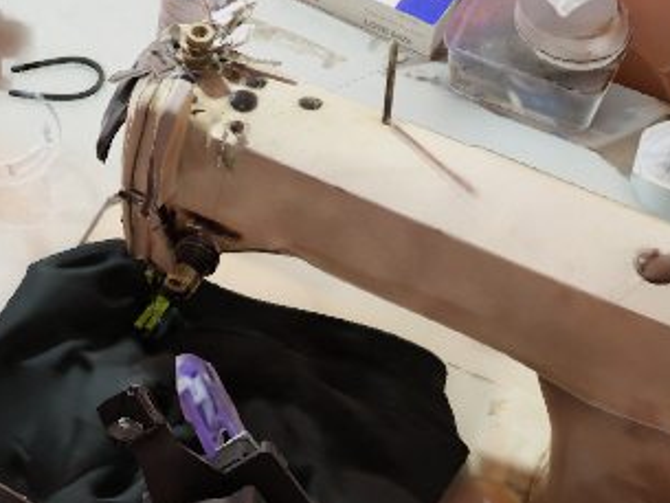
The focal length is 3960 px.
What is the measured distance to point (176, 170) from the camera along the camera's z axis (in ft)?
7.568

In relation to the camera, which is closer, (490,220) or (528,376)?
(490,220)

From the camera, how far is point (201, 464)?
7.093 feet

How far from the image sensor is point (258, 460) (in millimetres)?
2164

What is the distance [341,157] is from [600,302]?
0.173 meters

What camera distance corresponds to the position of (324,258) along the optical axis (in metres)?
2.307

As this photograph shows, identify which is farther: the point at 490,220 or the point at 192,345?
the point at 192,345

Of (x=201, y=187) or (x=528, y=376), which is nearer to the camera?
(x=201, y=187)

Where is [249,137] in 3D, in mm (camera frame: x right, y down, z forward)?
(-49, -66, 2284)

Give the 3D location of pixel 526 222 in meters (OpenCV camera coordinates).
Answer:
(0.109, -0.016, 2.263)

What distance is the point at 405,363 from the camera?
2.456m

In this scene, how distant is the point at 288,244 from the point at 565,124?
14.12 inches

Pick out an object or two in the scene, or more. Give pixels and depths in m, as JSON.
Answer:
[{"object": "translucent plastic container", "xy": [563, 5], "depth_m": 2.528}, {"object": "purple thread snips", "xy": [194, 396], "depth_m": 2.288}, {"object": "cream sewing machine", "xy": [556, 284], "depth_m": 2.247}]

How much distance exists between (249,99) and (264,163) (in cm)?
4.2

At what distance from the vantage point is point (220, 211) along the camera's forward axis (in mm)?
2317

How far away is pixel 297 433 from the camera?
2.327 meters

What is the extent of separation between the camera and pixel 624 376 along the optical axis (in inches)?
89.29

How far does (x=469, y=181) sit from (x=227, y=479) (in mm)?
242
